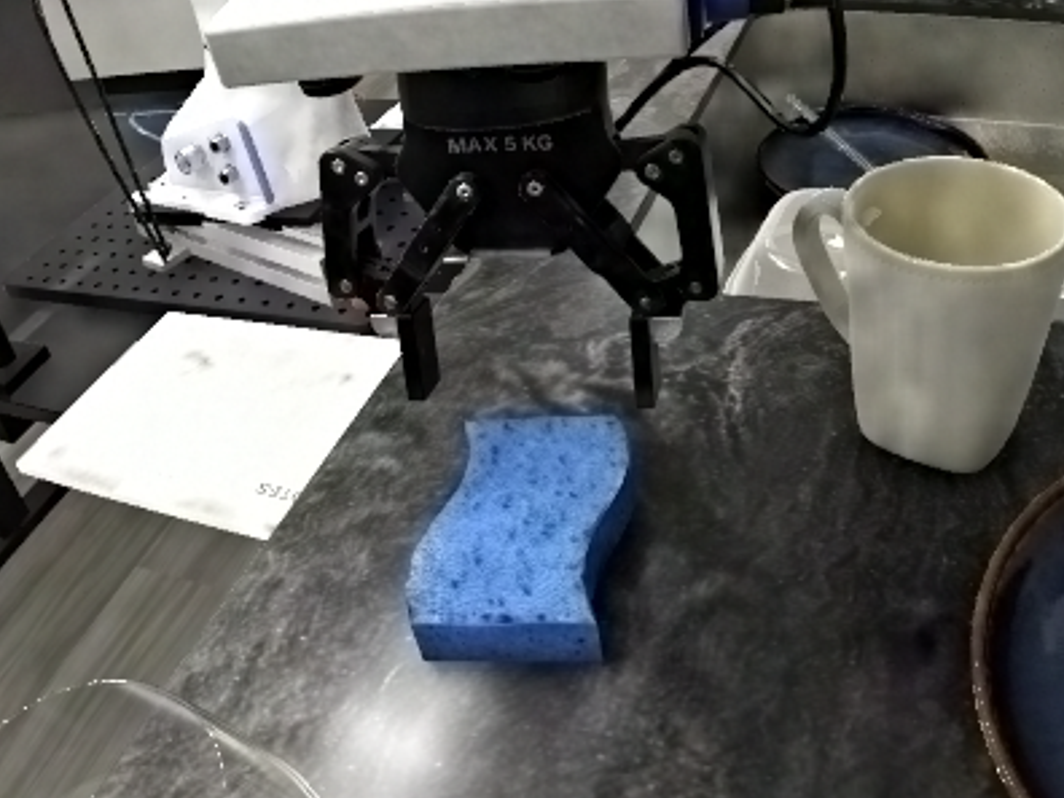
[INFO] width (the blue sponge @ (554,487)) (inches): 3.1
